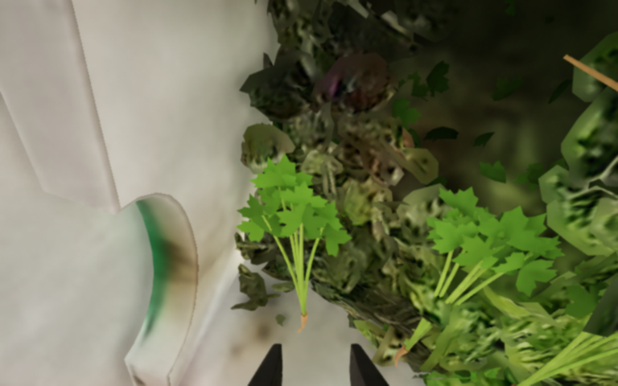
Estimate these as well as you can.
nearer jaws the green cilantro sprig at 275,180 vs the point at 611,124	The green cilantro sprig at 275,180
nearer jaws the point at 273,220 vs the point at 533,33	The point at 273,220
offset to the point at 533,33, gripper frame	10.0 cm right, 12.0 cm up, 6.8 cm forward
